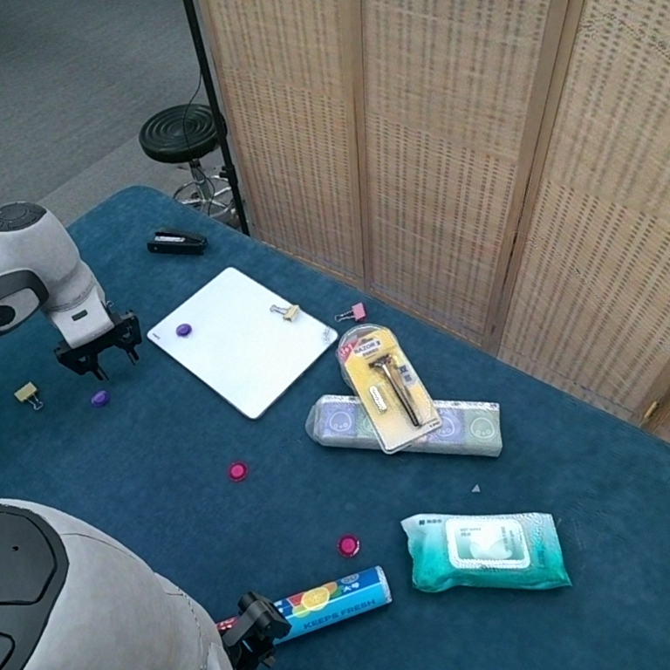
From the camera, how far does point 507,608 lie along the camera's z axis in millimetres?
720

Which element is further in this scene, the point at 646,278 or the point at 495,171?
the point at 495,171

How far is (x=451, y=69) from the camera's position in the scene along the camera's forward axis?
1.190 m

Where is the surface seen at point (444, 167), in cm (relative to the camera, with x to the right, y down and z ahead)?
(27.3, -41.6, 138.5)

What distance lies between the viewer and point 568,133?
1.093m

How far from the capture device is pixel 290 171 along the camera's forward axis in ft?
5.798

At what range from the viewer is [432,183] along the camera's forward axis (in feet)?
4.747

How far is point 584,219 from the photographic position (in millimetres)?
1153

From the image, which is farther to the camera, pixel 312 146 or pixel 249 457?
pixel 312 146

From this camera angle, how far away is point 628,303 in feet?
3.735

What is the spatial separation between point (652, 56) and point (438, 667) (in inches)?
37.09

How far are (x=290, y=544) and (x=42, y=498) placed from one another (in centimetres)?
40.1

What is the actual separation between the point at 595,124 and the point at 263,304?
2.303ft

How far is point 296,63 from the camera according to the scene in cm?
144.7

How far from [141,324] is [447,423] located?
60.8cm

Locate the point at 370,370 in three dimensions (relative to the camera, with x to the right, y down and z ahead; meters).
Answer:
(0.055, 0.055, 0.872)

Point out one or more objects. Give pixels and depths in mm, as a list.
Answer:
- yellow razor package (390, 387): 845 mm
- black stapler (188, 241): 1171 mm
- dark stand (214, 105): 1640 mm
- whiteboard (237, 372): 973 mm
- green wet wipes pack (532, 535): 729 mm

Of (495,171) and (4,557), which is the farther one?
(495,171)
